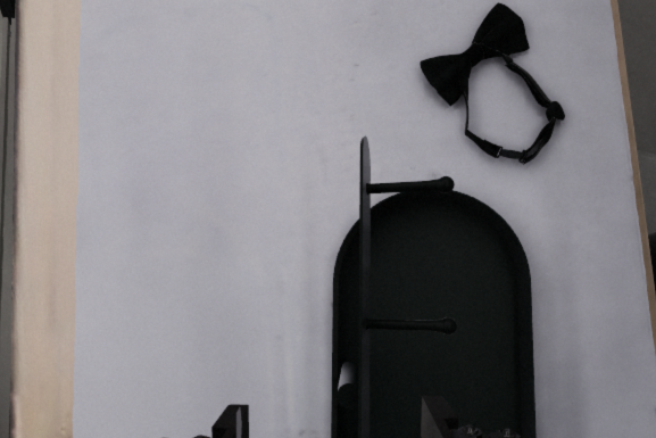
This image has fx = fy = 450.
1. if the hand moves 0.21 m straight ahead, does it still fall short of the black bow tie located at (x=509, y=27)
Yes.
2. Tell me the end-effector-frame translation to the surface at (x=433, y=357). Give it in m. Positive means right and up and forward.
0.083, -0.041, 0.223
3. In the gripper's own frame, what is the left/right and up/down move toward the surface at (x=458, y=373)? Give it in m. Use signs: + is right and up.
0.103, -0.054
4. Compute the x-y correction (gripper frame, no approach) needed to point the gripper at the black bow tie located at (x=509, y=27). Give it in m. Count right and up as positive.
0.154, 0.245
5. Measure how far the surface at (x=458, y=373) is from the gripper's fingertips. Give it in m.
0.248
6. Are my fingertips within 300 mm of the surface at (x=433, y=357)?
Yes.
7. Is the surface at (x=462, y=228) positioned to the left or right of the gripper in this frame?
right
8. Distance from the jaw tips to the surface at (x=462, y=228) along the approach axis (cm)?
24.3
